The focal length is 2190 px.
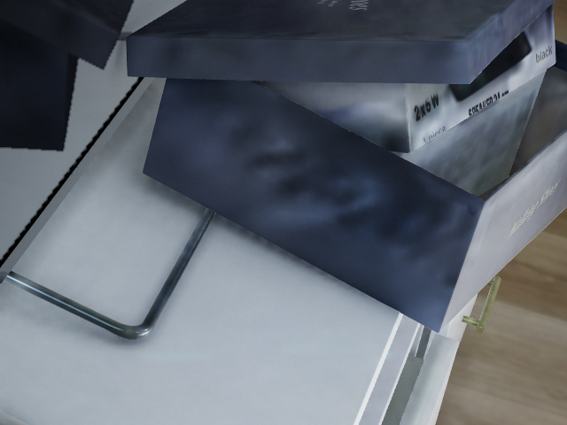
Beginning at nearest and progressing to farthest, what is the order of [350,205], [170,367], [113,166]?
[170,367] → [350,205] → [113,166]

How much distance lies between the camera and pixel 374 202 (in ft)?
5.284

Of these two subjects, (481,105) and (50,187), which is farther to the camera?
(481,105)

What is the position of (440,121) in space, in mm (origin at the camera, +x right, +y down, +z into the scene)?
(118, -68, 1640)

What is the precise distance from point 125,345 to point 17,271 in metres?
0.110

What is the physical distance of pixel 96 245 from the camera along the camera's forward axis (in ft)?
5.334

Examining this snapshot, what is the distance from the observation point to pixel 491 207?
5.220 ft

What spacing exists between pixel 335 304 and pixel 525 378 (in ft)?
3.830

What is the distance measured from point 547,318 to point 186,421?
149.3cm

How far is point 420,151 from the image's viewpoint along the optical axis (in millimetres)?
1642

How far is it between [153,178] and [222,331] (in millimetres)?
186

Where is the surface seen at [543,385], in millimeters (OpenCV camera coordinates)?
(326, 217, 2745)

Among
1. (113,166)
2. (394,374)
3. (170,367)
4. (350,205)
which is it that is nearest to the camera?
(170,367)

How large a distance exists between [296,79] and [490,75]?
0.583ft

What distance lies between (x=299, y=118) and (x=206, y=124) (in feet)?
0.267

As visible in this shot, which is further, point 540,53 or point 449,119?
point 540,53

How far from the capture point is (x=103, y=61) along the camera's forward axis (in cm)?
161.4

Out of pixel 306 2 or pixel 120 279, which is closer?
pixel 120 279

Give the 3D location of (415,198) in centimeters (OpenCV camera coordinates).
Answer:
(9.6, -1.0, 159.3)

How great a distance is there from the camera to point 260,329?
5.157 ft

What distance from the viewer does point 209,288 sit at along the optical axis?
1607mm

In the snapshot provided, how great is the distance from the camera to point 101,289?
1576 mm

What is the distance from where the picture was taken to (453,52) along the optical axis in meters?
1.560
